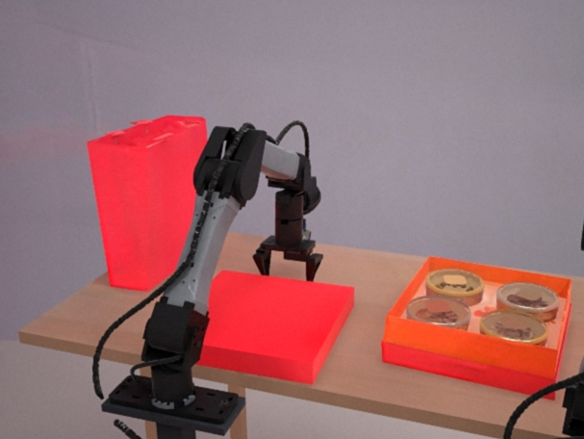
> What's the length of the vector from the round container at (461, 288) to the surface at (179, 137)? Reply in plain English.
The distance of the round container at (461, 288) from the surface at (179, 137) is about 2.2 feet.
> What's the length of the vector from the surface at (420, 270) to the surface at (214, 282)? Reply in plain English.
The distance of the surface at (420, 270) from the surface at (214, 282) is about 1.4 feet.
> What's the length of the vector from the surface at (244, 158) to the surface at (268, 326)? Reply in plain English.
The distance of the surface at (244, 158) from the surface at (268, 326) is about 1.0 feet.
> What's the length of the vector from the surface at (94, 184) to the surface at (251, 315)? Reply in plain English.
The distance of the surface at (94, 184) from the surface at (251, 315) is about 1.4 feet.
